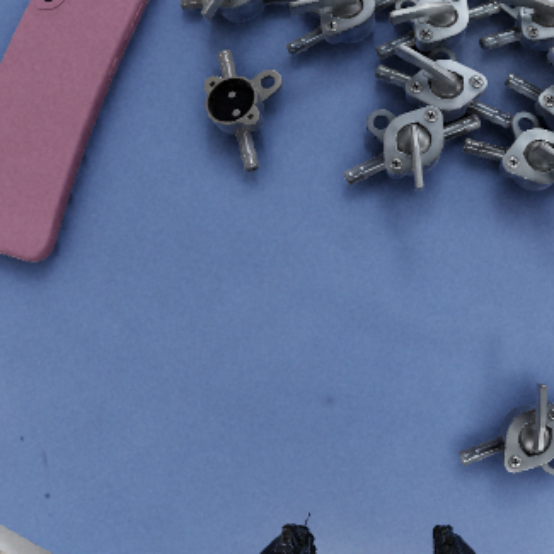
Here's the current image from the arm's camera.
At what distance from the camera does the surface at (430, 316) appear? about 195 millimeters
Can you tell me which is farther away, the metal fitting seen at (529, 433) or the phone seen at (12, 188)? the phone
depth from camera for the surface at (205, 67) about 224 millimeters
how far between the metal fitting seen at (529, 433) and the phone seen at (12, 188) about 240 millimeters
Looking at this photo, what's the depth of the surface at (282, 207)? about 211 millimeters
How much distance lies between the surface at (324, 179) and the surface at (282, 207), point to point? about 20 millimeters
How far does the camera sit from the surface at (399, 227)? about 200 millimeters
What's the range from the camera to the surface at (324, 179)? about 208 millimeters
